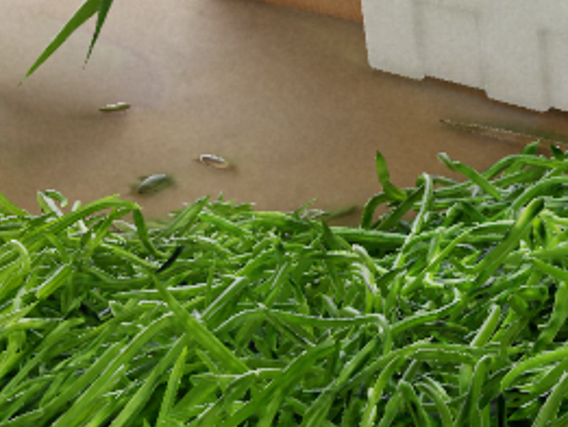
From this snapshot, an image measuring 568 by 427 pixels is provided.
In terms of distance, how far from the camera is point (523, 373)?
2969 mm

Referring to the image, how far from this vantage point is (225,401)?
2939mm

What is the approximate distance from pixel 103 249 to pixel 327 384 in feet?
1.278

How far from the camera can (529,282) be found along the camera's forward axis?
313.5 centimetres

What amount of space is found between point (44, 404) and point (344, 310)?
300 millimetres

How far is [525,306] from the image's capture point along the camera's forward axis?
3.082m

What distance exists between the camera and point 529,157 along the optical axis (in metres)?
3.566

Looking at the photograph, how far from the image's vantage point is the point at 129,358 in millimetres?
3071

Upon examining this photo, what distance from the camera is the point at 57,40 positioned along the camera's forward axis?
112.01 inches

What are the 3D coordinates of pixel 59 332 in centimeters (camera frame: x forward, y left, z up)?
(316.1, 21.7, -11.5)

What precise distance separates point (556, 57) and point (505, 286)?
72.1cm

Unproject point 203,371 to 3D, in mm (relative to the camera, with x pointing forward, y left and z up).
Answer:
(3077, 76, -149)

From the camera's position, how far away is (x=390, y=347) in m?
3.010

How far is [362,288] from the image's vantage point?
3.115 metres

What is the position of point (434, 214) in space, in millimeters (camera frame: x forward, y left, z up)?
(3496, -161, -1)
